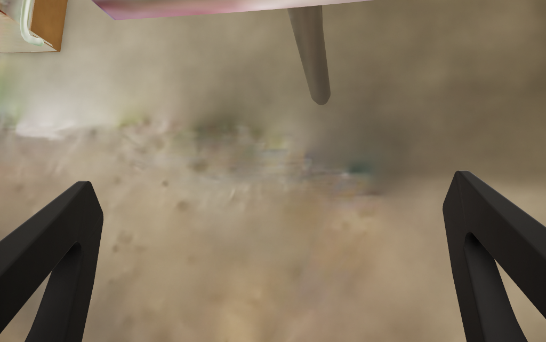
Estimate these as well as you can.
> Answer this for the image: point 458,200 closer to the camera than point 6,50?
yes
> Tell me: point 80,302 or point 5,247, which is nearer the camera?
point 5,247
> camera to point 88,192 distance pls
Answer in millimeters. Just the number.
113
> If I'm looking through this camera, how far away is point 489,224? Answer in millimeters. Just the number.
96
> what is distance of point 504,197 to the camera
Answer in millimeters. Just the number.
98
